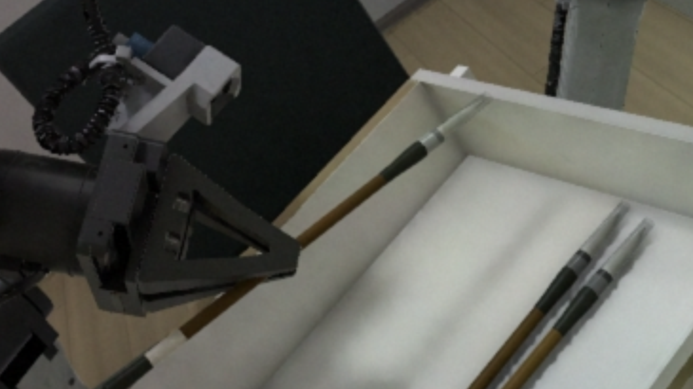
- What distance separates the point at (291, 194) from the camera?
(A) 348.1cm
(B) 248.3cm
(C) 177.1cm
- C
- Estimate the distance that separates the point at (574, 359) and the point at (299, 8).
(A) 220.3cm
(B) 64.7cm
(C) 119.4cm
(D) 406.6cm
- C
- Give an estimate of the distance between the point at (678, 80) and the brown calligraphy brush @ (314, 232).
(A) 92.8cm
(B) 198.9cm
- B
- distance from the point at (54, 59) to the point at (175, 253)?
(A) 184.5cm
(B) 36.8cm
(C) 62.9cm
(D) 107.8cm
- D
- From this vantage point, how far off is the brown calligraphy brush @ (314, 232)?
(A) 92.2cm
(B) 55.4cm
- B
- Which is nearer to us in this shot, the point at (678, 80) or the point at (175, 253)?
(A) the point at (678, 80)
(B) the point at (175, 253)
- B
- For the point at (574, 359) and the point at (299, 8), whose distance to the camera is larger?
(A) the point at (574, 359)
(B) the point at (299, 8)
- B
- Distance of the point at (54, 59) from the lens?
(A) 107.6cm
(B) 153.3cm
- B
